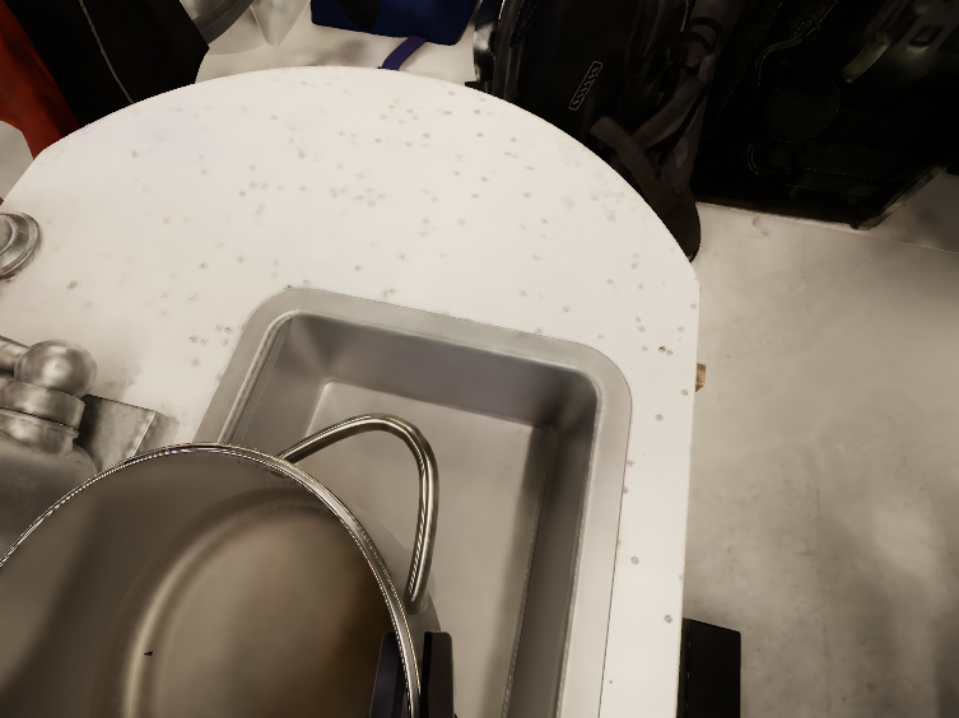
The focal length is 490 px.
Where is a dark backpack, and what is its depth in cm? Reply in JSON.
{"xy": [683, 84], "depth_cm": 70.0}
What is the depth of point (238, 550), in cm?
18.2
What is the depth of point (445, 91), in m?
0.303
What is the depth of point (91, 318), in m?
0.245
